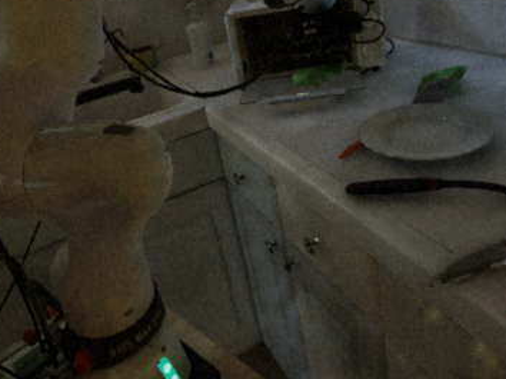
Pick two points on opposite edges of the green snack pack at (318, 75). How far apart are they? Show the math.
Physical size: about 11.7 cm
Edge pixels: (293, 81), (344, 70)
Size in the image = sqrt((344 - 293)^2 + (81 - 70)^2) = 52 px
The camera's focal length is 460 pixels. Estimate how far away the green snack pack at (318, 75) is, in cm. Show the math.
Distance = focal length * physical size / size in the image = 460 * 11.7 / 52 = 103.5 cm
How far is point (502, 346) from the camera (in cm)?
45.2
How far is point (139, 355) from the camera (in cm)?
55.7
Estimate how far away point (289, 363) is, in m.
1.262
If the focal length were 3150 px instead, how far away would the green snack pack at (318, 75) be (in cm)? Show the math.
Distance = focal length * physical size / size in the image = 3150 * 11.7 / 52 = 708.8 cm
